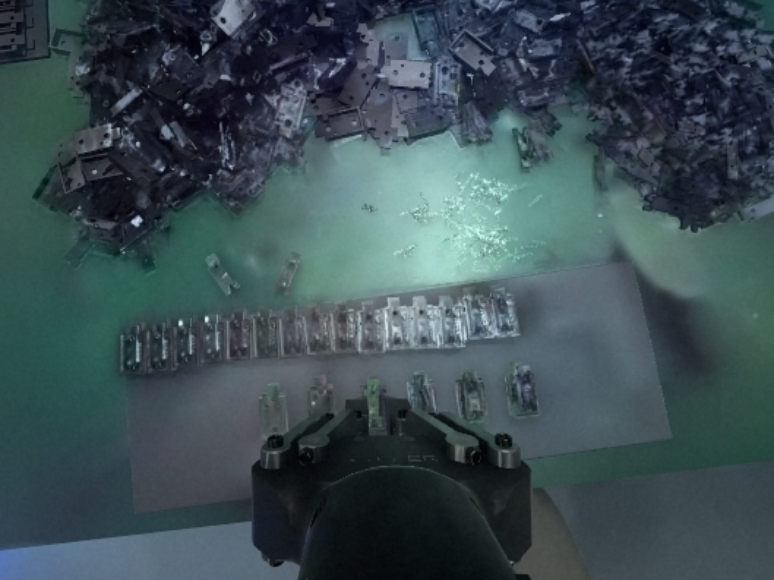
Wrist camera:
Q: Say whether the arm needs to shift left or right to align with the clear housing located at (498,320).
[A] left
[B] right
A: B
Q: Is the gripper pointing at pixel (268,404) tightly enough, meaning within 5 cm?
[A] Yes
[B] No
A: B
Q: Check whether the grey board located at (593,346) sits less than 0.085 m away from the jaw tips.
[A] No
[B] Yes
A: A
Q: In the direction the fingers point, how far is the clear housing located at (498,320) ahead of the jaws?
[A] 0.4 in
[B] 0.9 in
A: A
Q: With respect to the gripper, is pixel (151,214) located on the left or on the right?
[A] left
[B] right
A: A
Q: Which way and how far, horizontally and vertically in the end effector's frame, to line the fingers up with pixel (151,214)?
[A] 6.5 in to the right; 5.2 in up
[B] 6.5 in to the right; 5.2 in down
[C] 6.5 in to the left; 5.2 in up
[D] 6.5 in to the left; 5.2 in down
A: C
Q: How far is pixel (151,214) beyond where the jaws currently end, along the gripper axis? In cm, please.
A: 1.6 cm.
